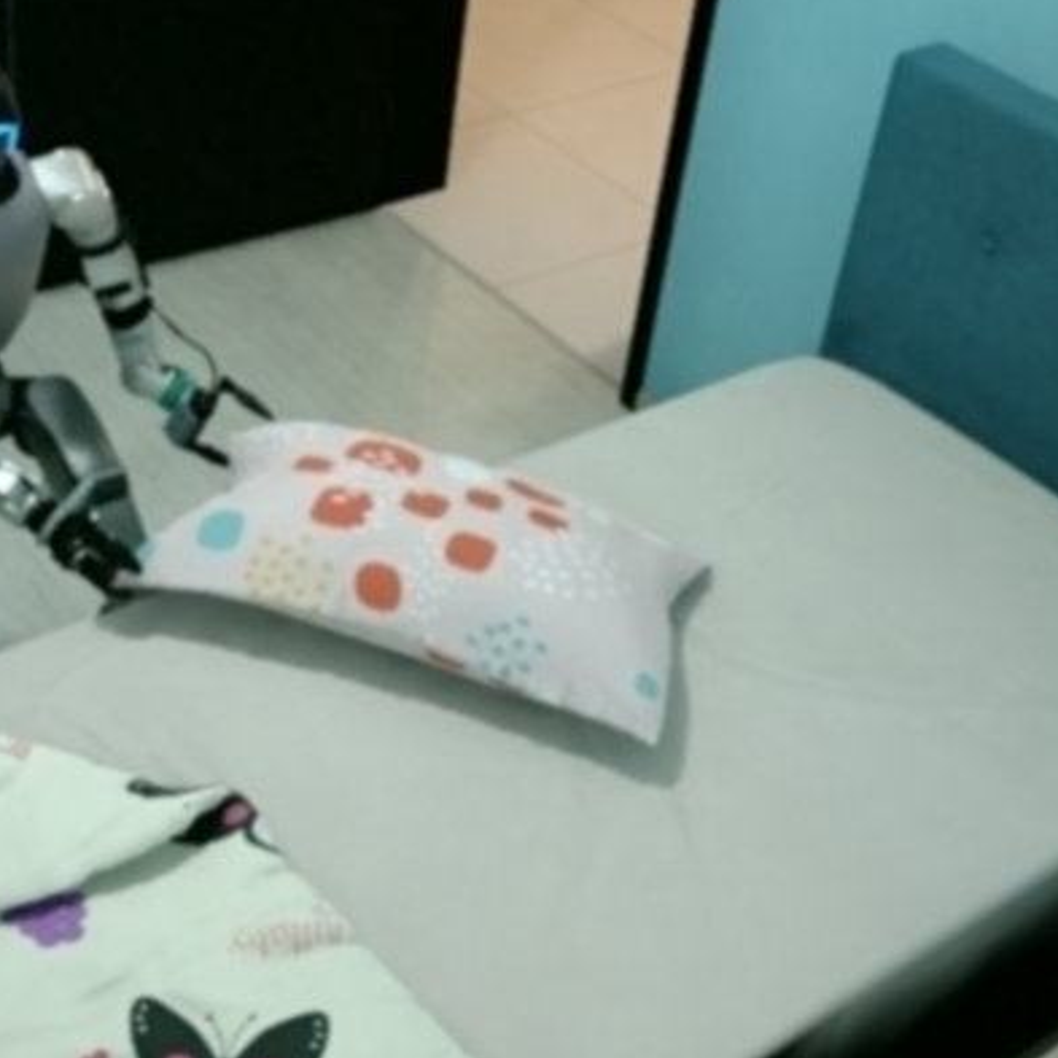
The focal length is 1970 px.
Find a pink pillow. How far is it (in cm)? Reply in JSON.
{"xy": [547, 585], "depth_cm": 226.1}
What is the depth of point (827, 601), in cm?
251.9
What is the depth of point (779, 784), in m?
2.242
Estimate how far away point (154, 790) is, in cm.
206.5
